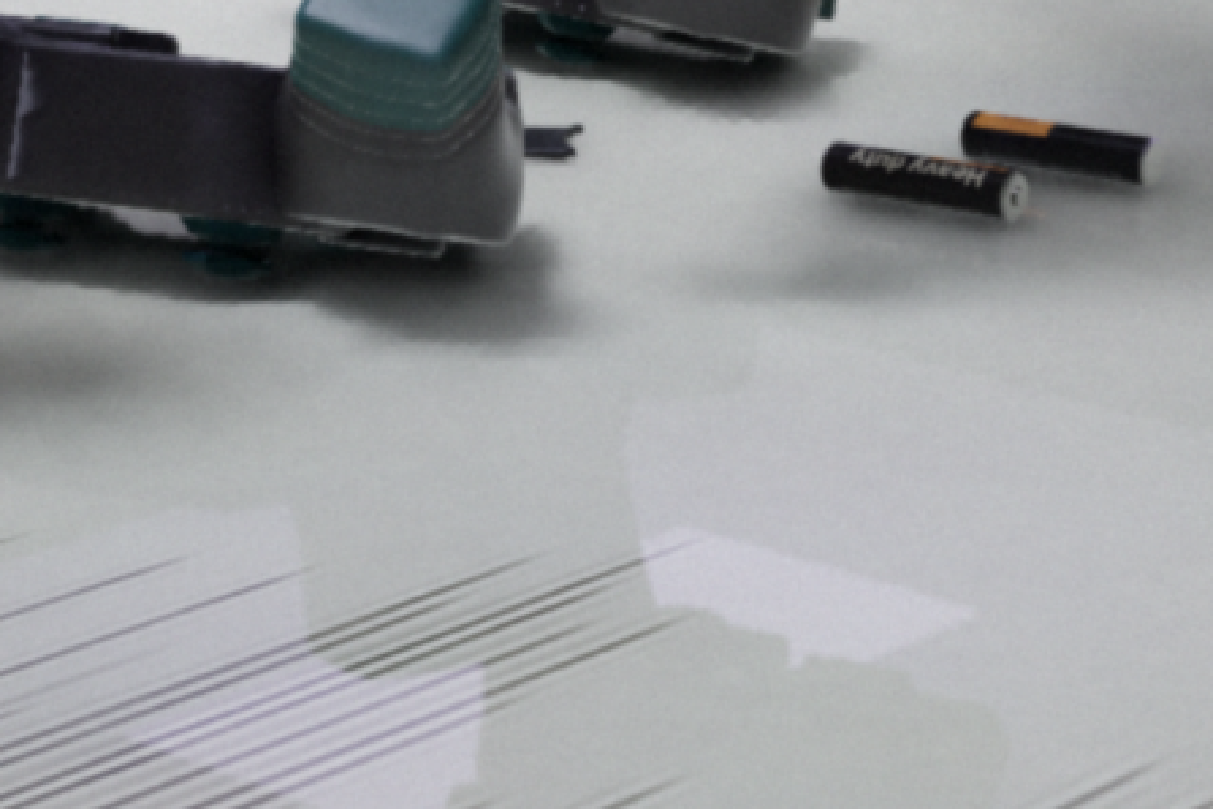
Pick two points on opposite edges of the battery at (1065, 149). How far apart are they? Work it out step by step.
True size ≈ 4.4 cm
Opposite edges: (960, 133), (1163, 164)
Size in the image = √((1163 - 960)² + (164 - 133)²) = 205 px
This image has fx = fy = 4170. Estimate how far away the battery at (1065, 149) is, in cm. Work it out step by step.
Distance from the camera = focal length · true size / size in the image = 4170 · 4.4 / 205 = 89.5 cm
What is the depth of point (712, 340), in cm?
73.8
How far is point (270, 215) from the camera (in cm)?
76.0
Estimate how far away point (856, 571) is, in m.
0.620
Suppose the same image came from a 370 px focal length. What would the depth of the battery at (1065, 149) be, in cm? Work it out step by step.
Distance from the camera = focal length · true size / size in the image = 370 · 4.4 / 205 = 7.9 cm
